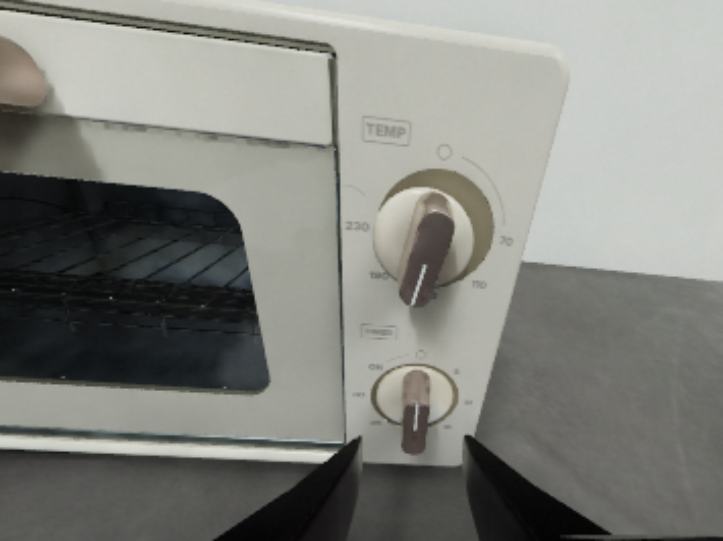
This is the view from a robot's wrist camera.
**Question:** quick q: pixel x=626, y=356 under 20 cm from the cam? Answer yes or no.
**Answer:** No

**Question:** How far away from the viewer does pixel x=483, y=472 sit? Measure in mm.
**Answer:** 80 mm

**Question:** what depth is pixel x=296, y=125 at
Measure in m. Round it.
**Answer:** 0.10 m

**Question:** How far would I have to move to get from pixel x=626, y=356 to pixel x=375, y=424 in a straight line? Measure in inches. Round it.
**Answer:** 12 in

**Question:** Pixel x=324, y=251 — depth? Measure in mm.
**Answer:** 120 mm

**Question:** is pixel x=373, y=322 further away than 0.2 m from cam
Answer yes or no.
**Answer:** No

